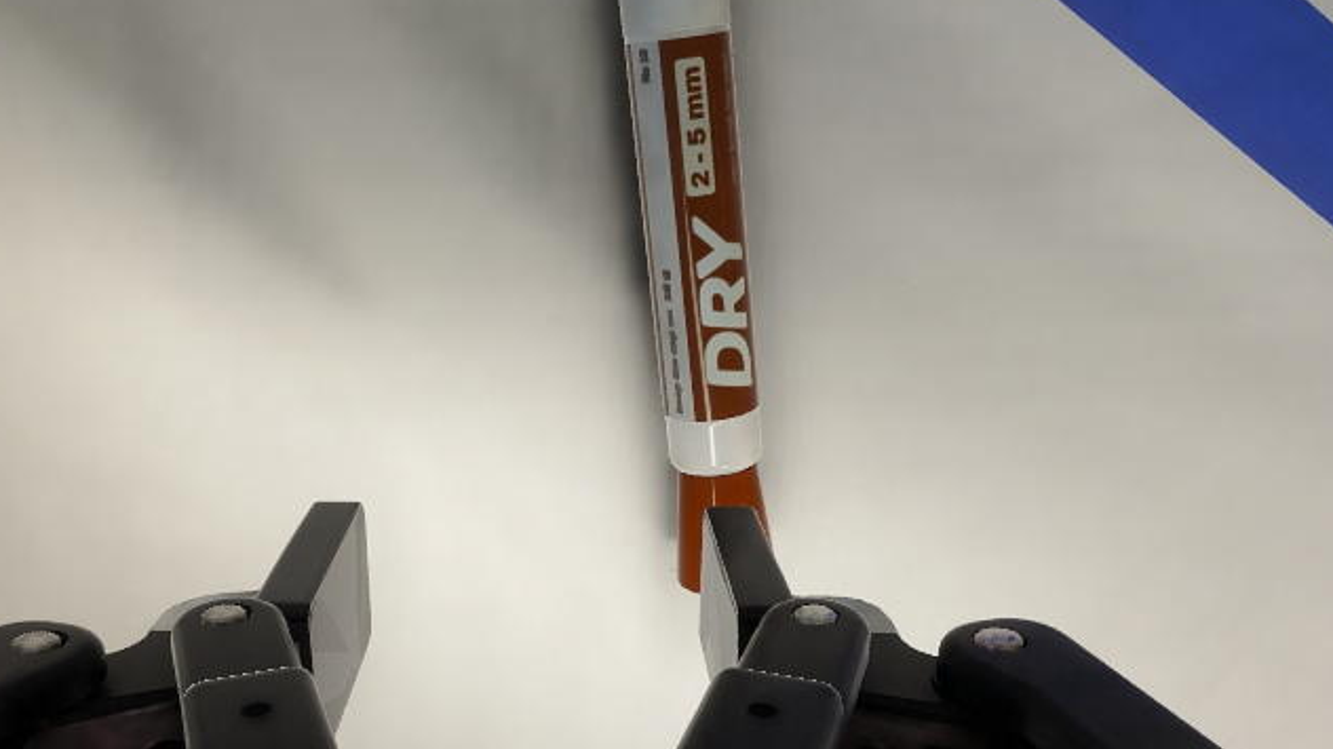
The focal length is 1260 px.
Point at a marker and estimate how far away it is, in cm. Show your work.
Location: (697, 165)
Edges: (645, 234), (746, 226)
Apparent size = sqrt((746 - 645)^2 + (234 - 226)^2) = 101 px
True size ≈ 1.7 cm
Depth = focal length * true size / apparent size = 1260 * 1.7 / 101 = 21.2 cm
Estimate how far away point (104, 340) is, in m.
0.24
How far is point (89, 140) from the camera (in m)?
0.22
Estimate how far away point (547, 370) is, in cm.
23.8
